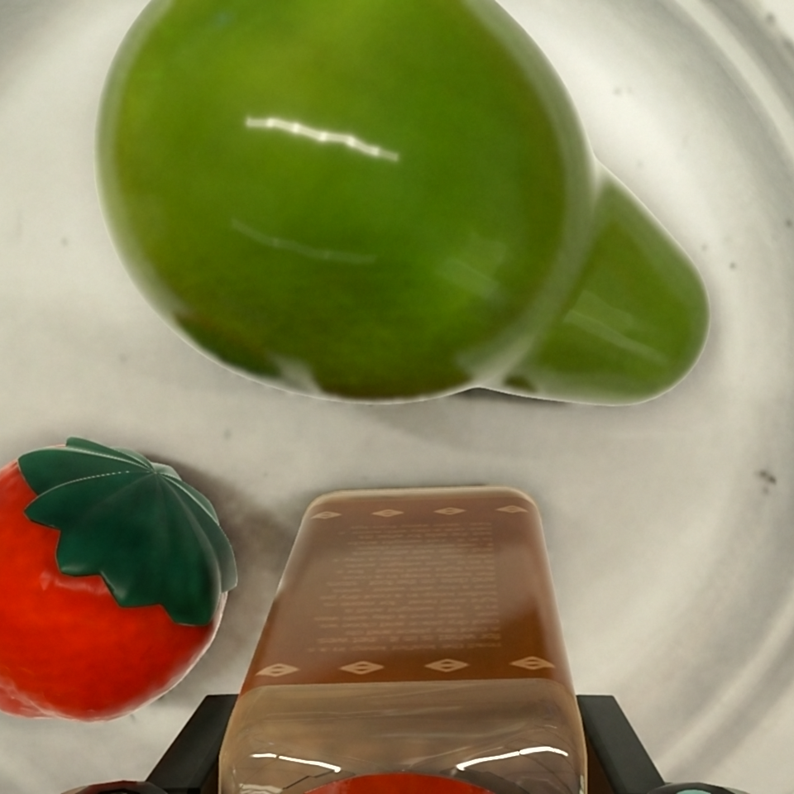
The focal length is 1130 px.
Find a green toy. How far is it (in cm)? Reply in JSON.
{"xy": [249, 216], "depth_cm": 13.2}
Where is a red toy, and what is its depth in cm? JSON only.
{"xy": [102, 630], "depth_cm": 16.9}
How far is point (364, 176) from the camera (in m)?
0.131
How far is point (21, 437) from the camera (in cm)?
20.7
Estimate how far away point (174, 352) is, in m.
0.203
